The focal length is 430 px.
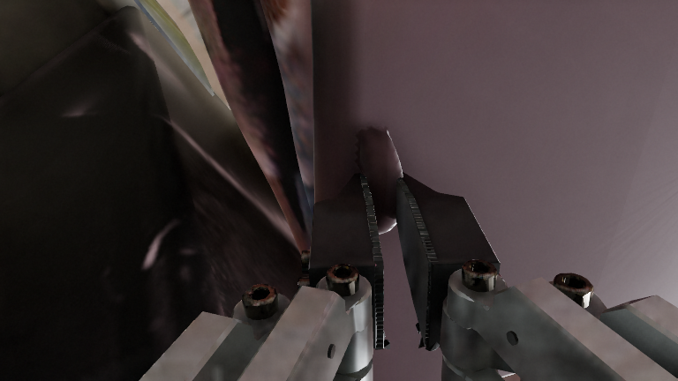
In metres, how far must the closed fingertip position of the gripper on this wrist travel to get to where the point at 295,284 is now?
0.22

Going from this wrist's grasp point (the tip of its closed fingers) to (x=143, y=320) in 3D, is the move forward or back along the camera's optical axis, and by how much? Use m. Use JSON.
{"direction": "forward", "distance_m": 0.059}

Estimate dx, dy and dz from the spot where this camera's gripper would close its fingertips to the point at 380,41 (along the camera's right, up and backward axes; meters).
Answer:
(-0.001, 0.035, 0.023)

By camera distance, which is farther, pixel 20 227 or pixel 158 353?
pixel 20 227

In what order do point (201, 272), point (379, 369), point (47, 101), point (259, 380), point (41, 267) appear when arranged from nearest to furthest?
1. point (259, 380)
2. point (379, 369)
3. point (201, 272)
4. point (41, 267)
5. point (47, 101)

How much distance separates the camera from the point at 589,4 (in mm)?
124

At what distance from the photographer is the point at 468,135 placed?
0.441 ft

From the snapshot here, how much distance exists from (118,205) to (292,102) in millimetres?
180

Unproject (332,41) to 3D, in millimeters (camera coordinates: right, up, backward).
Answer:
(-2, 39, -113)

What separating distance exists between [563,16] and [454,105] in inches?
1.56

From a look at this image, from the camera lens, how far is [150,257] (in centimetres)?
22.0

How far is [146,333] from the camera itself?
7.45 inches

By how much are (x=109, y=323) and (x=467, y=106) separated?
188 mm

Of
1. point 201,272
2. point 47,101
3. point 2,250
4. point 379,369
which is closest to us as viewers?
point 379,369

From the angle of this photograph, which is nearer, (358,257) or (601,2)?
(358,257)

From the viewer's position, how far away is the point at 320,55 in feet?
0.39

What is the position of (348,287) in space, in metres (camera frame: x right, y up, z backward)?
(0.001, -0.015, -0.066)

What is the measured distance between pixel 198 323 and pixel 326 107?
0.08 metres

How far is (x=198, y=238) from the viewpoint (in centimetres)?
23.0

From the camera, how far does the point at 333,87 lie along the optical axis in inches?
4.67

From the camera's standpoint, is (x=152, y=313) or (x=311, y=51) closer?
(x=311, y=51)

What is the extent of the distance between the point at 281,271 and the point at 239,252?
6.3 cm

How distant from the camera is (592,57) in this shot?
0.13 meters

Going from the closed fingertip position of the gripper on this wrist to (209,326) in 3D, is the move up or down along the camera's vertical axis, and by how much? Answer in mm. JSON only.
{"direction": "down", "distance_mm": 21}

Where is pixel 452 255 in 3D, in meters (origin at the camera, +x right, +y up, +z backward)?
(0.021, -0.012, -0.078)

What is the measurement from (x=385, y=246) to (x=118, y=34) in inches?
18.41

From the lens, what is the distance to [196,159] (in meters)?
0.33
